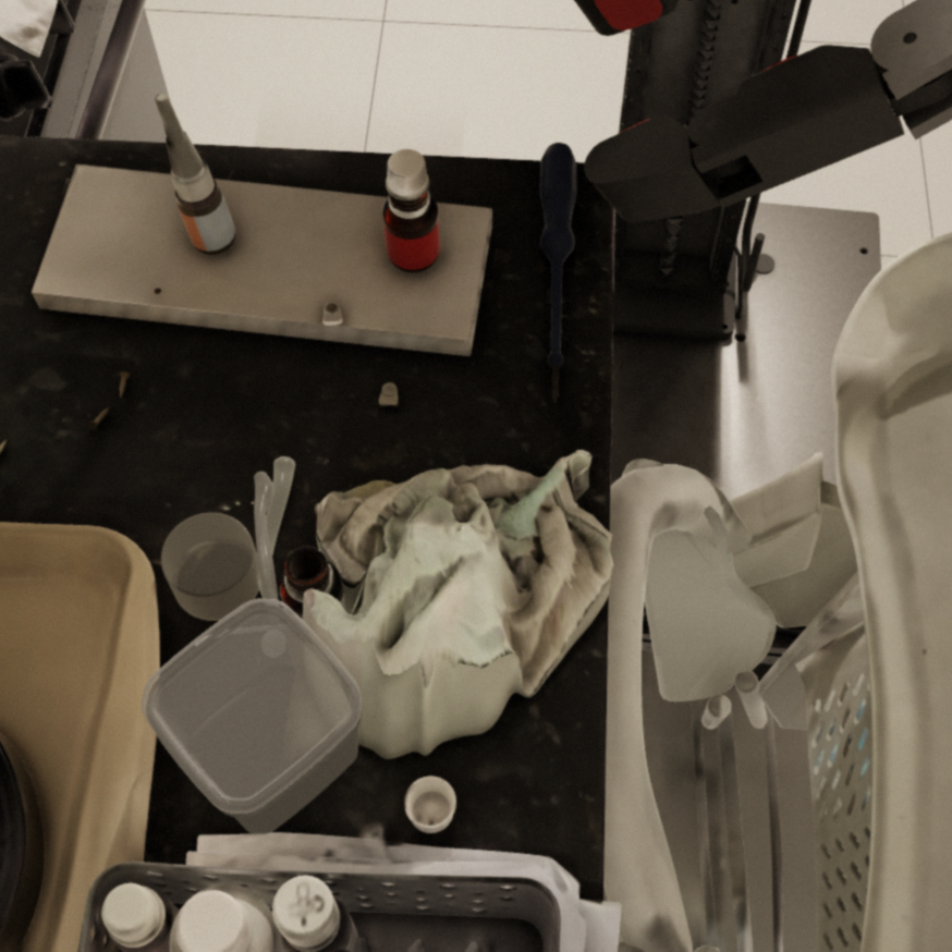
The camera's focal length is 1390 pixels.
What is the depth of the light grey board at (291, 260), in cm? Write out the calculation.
Actual size ≈ 26.3 cm
Opposite edges: (51, 234), (482, 282)
Size in the image = sqrt((482 - 51)^2 + (282 - 234)^2) = 434 px
Distance = focal length * actual size / size in the image = 1390 * 26.3 / 434 = 84.2 cm
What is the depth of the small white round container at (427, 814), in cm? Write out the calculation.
Actual size ≈ 2.5 cm
Opposite edges: (411, 823), (449, 785)
Size in the image = sqrt((449 - 411)^2 + (823 - 785)^2) = 54 px
Distance = focal length * actual size / size in the image = 1390 * 2.5 / 54 = 64.4 cm
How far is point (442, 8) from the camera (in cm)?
242.1
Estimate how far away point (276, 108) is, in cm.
230.0
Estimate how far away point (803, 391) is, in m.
1.550
